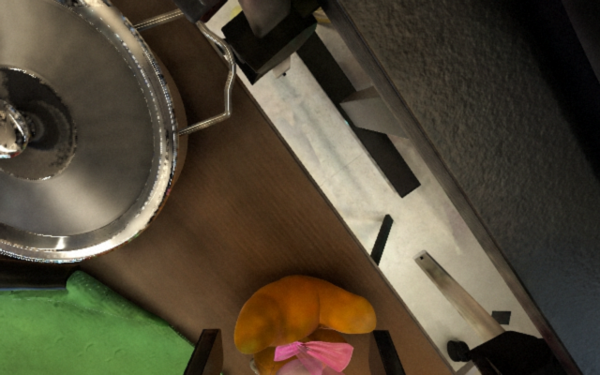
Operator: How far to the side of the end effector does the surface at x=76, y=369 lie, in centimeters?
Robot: 12.4cm left
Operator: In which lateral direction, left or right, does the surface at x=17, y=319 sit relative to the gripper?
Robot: left
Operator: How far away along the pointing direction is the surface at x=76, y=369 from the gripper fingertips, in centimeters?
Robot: 1.1cm
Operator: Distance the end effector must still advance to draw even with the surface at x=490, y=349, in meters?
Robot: 0.049m
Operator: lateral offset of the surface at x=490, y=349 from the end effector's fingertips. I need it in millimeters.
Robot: 140mm right
